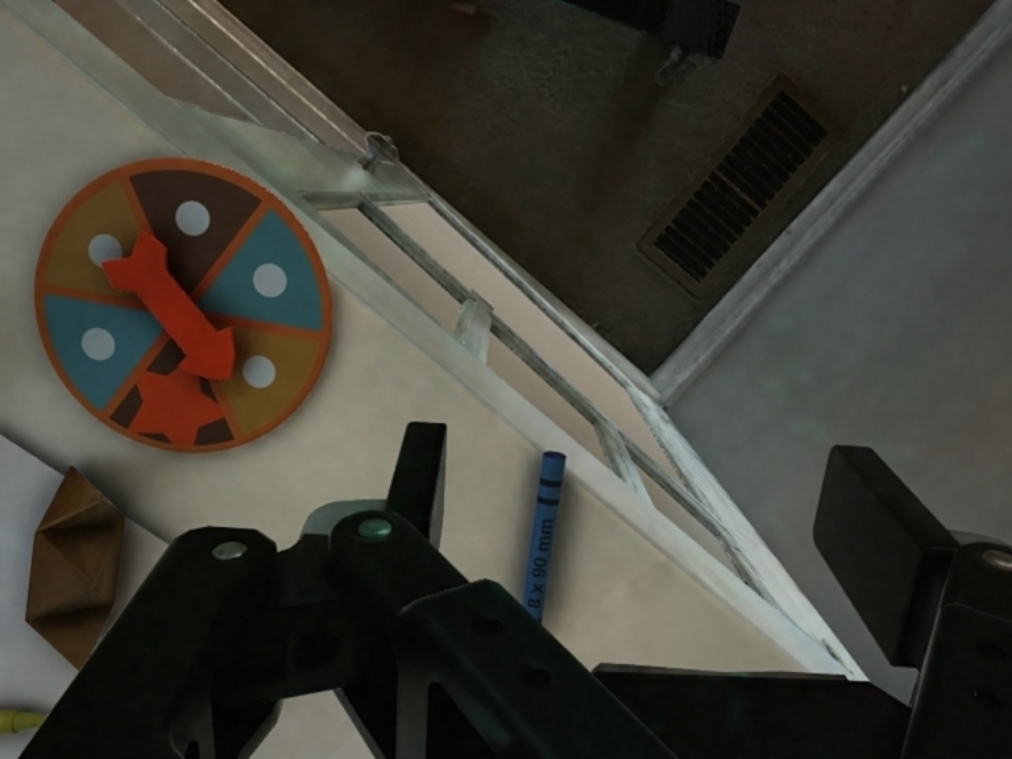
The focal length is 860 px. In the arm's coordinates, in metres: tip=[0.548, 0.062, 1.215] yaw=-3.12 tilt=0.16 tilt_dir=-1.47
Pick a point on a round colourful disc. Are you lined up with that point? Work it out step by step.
Round colourful disc: at (185, 268)
Spot straight below the gripper: (521, 227)
Gap right in the image: about -0.130 m
Gap up in the image: about 0.021 m, ignoring height (the point only appears below the landing spot because of the viewpoint)
Image right, in the arm's axes = (cos(yaw), sin(yaw)) = (cos(-3.12), sin(-3.12)) = (-1.000, -0.022)
Image up, in the arm's axes = (-sin(yaw), cos(yaw)) = (0.022, -1.000)
Move = gap right * image right + gap up * image up = -0.130 * (-1.000, -0.022) + 0.021 * (0.022, -1.000) = (0.130, -0.018) m
New position = tip + move = (0.548, 0.062) + (0.130, -0.018) = (0.678, 0.044) m
Length of the move = sqrt(0.130^2 + (-0.018)^2) = 0.131 m
Lined up (within 0.02 m)? 0.131 >= 0.02, so no
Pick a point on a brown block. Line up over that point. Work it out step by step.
Brown block: at (74, 536)
Spot straight below the gripper: (521, 227)
Gap right in the image: about -0.163 m
Gap up in the image: about -0.070 m
Image right, in the arm's axes = (cos(yaw), sin(yaw)) = (cos(-3.12), sin(-3.12)) = (-1.000, -0.022)
Image up, in the arm's axes = (-sin(yaw), cos(yaw)) = (0.022, -1.000)
Move = gap right * image right + gap up * image up = -0.163 * (-1.000, -0.022) + (-0.070) * (0.022, -1.000) = (0.161, 0.074) m
New position = tip + move = (0.548, 0.062) + (0.161, 0.074) = (0.709, 0.136) m
Length of the move = sqrt(0.161^2 + 0.074^2) = 0.177 m
Already lined up (within 0.02 m)? 0.177 >= 0.02, so no
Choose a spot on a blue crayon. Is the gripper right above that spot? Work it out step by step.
Blue crayon: at (536, 605)
Spot straight below the gripper: (521, 227)
Gap right in the image: about -0.008 m
Gap up in the image: about -0.089 m
Image right, in the arm's axes = (cos(yaw), sin(yaw)) = (cos(-3.12), sin(-3.12)) = (-1.000, -0.022)
Image up, in the arm's axes = (-sin(yaw), cos(yaw)) = (0.022, -1.000)
Move = gap right * image right + gap up * image up = -0.008 * (-1.000, -0.022) + (-0.089) * (0.022, -1.000) = (0.006, 0.089) m
New position = tip + move = (0.548, 0.062) + (0.006, 0.089) = (0.554, 0.151) m
Length of the move = sqrt(0.006^2 + 0.089^2) = 0.089 m
Lined up (within 0.02 m)? 0.089 >= 0.02, so no
